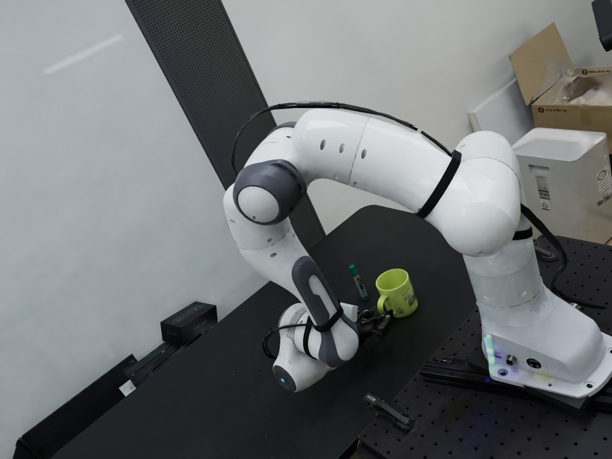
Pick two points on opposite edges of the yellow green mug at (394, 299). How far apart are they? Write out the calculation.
Physical size ≈ 12.5 cm
Edges: (385, 271), (401, 317)
Size in the image = √((401 - 385)² + (317 - 271)²) = 49 px
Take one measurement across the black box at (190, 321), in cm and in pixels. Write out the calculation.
Physical size ≈ 23.0 cm
Edges: (162, 339), (216, 307)
Size in the image = √((216 - 162)² + (339 - 307)²) = 63 px
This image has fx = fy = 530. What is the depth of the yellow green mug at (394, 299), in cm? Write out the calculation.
Depth = focal length · physical size / size in the image = 530 · 12.5 / 49 = 135.2 cm
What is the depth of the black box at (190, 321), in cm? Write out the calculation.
Depth = focal length · physical size / size in the image = 530 · 23.0 / 63 = 193.5 cm
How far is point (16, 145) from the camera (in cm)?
163.3
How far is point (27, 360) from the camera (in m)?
1.787
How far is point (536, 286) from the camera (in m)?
0.850
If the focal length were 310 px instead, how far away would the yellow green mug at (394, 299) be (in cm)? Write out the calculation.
Depth = focal length · physical size / size in the image = 310 · 12.5 / 49 = 79.1 cm
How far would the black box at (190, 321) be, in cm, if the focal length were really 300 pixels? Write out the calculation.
Depth = focal length · physical size / size in the image = 300 · 23.0 / 63 = 109.5 cm
